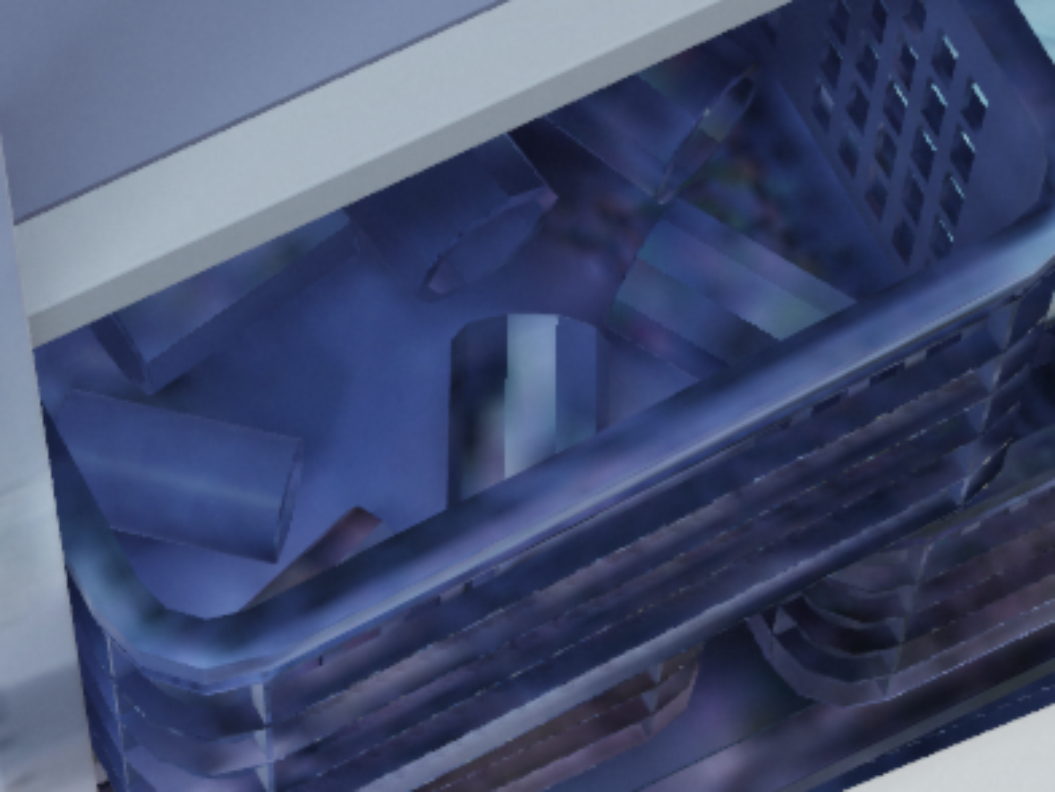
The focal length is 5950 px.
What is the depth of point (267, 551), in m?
1.84
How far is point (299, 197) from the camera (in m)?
1.47
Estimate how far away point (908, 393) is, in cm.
173.7
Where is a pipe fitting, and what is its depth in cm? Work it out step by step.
Position in the image: (191, 495)
Opposite edges: (158, 539), (186, 413)
Apparent span = √((186 − 158)² + (539 − 413)²) = 129 px
Actual span ≈ 4.0 cm
Depth = focal length × actual span / apparent span = 5950 × 4.0 / 129 = 184.5 cm
